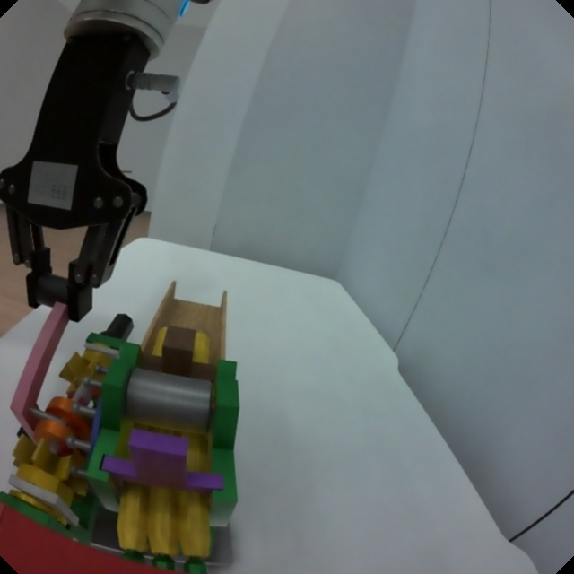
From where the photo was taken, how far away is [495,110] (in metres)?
0.29

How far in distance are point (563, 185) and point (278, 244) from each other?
712mm

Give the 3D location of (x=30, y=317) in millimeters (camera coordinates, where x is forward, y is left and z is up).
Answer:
(252, 351, -41)

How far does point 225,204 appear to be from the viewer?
73.9 cm

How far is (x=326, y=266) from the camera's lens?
0.84 meters

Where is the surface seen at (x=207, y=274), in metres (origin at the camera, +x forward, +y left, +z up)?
(0.577, 0.174, 0.027)

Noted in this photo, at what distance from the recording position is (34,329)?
23.7 centimetres

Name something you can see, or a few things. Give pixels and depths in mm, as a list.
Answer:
- roller (186, 405): 86 mm
- lever (51, 336): 96 mm

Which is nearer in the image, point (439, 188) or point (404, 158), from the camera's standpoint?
point (439, 188)

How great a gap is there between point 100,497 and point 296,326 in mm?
426

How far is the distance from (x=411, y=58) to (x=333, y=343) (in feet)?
2.79

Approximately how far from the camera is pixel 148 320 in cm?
35.5

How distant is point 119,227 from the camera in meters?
0.10

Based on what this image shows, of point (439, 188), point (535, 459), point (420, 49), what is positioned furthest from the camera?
point (420, 49)

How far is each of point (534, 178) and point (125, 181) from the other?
0.44 m

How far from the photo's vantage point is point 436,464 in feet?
0.77

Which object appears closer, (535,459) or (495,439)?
(535,459)

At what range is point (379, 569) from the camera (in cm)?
11.8
